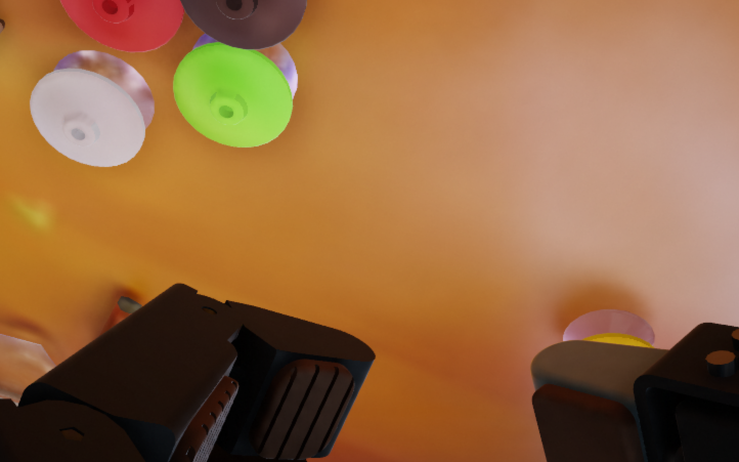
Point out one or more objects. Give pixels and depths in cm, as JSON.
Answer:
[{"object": "white plastic disc", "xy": [70, 108], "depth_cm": 17.7}, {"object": "green plastic disc", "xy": [240, 96], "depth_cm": 16.8}]

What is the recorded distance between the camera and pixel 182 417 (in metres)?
0.099

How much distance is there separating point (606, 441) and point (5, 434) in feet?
0.281

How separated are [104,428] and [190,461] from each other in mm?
14

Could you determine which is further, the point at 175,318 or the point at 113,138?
the point at 113,138

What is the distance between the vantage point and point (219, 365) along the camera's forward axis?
116 millimetres

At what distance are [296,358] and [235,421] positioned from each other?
1.4 centimetres

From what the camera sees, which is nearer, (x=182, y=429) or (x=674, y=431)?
(x=182, y=429)

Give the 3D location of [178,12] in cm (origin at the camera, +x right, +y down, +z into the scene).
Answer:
(-3.6, -4.1, 16.0)

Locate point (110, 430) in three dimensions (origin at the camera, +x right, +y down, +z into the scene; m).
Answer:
(-0.027, 0.021, 0.090)

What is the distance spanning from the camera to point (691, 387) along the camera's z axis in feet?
0.378

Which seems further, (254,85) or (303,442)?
(254,85)

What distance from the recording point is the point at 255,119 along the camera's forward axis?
17.2cm

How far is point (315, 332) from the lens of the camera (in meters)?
0.145

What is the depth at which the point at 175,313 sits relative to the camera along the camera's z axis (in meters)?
0.125

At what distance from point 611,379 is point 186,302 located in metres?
0.067

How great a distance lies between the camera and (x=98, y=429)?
89 millimetres

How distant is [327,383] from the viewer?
0.446ft
